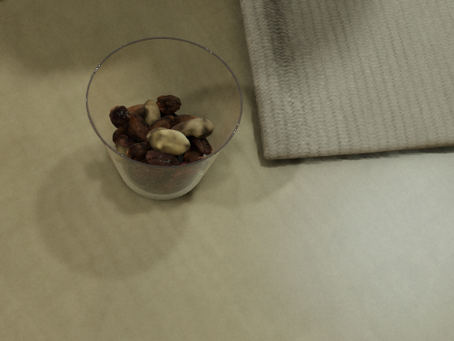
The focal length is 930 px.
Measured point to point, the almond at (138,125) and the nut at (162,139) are 0.7 in apart.
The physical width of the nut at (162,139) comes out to 0.6 in.
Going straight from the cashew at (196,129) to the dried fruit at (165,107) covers 1.0 in.
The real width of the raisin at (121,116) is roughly 0.5 in.
